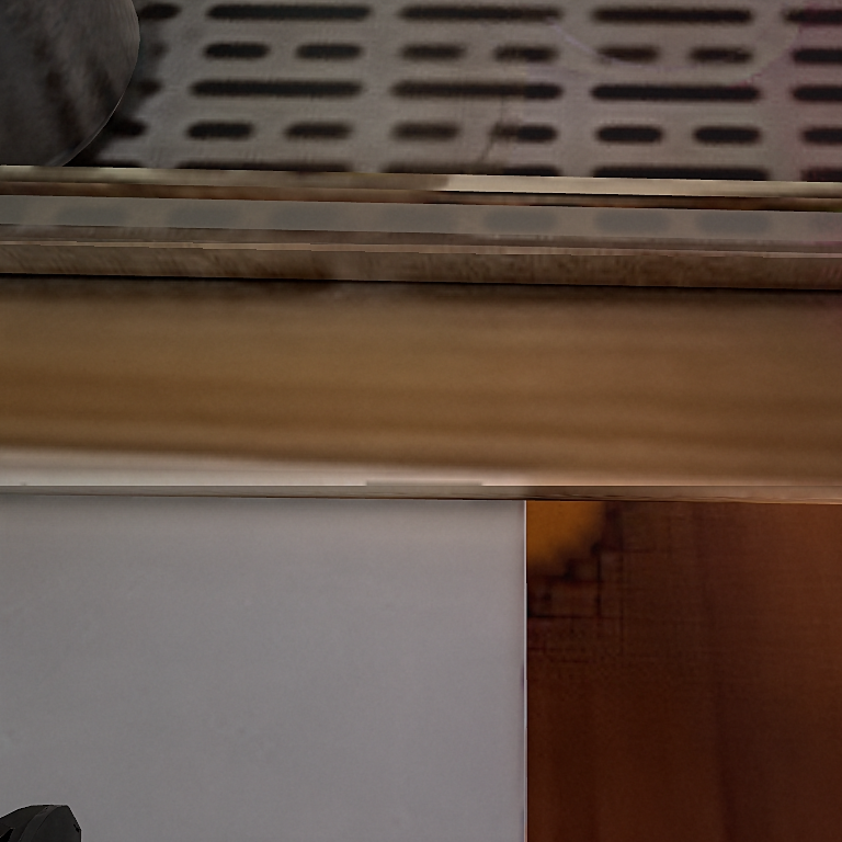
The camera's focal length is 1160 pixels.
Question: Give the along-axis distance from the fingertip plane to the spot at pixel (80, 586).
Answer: about 74 mm

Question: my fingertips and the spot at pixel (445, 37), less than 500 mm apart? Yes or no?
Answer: yes

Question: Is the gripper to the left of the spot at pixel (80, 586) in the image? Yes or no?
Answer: no

